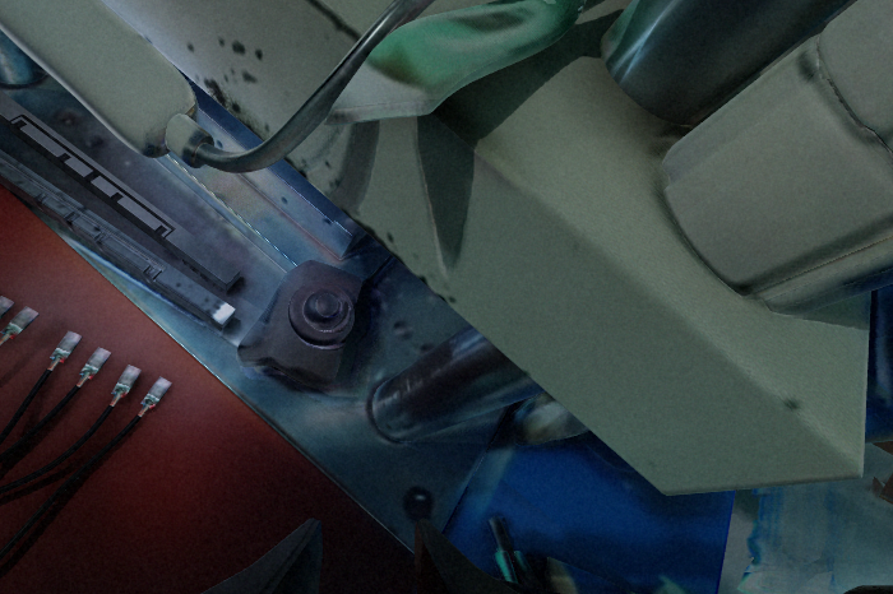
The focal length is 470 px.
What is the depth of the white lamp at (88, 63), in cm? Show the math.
Real span ≈ 2.7 cm
Opposite edges: (66, 89), (126, 22)
Span in the image = √((126 - 66)² + (89 - 22)²) = 90 px
Depth = focal length · real span / span in the image = 470 · 2.7 / 90 = 14.1 cm
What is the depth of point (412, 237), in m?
0.133
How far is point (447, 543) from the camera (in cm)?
9.0
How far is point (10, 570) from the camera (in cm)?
22.1
